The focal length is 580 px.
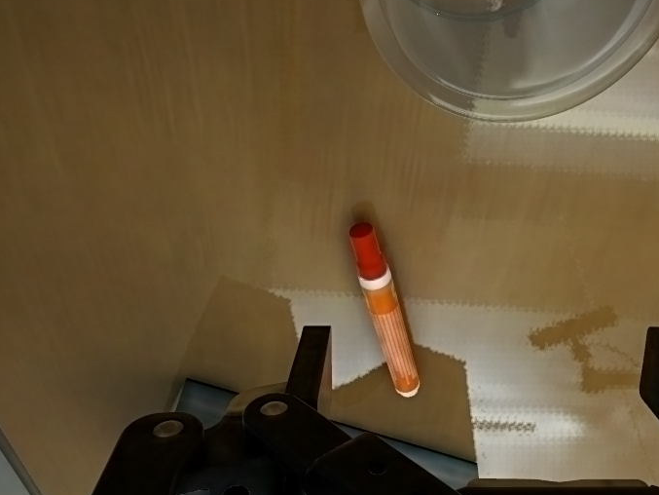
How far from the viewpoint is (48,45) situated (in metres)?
0.246

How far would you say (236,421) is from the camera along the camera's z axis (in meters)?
0.120

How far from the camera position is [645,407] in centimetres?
37.3

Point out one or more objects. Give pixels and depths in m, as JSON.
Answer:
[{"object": "orange marker", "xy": [405, 366], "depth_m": 0.339}]

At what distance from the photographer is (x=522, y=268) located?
302mm

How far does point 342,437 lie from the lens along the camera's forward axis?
10.3cm

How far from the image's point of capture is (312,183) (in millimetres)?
278

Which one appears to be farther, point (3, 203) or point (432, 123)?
point (3, 203)

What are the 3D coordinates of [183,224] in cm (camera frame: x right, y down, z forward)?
(-7.3, -1.2, 30.2)

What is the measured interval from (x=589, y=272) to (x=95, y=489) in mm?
271

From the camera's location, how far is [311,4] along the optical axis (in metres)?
0.224

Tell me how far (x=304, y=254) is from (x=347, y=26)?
12.3 centimetres

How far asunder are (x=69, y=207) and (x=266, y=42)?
13.6cm

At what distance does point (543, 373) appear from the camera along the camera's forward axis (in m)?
0.358

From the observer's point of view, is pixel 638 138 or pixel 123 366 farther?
pixel 123 366

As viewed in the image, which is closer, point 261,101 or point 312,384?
point 312,384

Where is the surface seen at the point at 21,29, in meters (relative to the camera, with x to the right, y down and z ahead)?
(-0.121, -0.086, 0.243)

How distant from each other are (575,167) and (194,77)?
0.568ft
